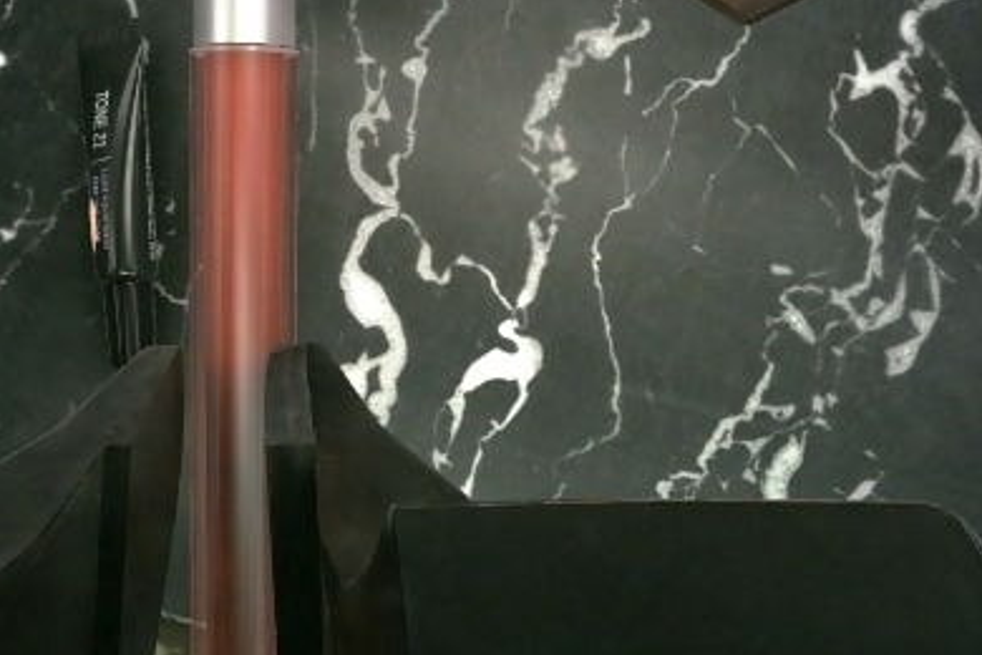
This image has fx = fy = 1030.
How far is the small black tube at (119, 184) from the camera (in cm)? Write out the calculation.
Physical span ~ 7.5 cm
Edges: (108, 22), (126, 281)
Span in the image = sqrt((126 - 108)**2 + (281 - 22)**2) = 260 px
Depth = focal length * physical span / span in the image = 1030 * 7.5 / 260 = 29.7 cm
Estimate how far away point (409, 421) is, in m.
0.308
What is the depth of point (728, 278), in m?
0.310
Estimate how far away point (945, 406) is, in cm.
31.1
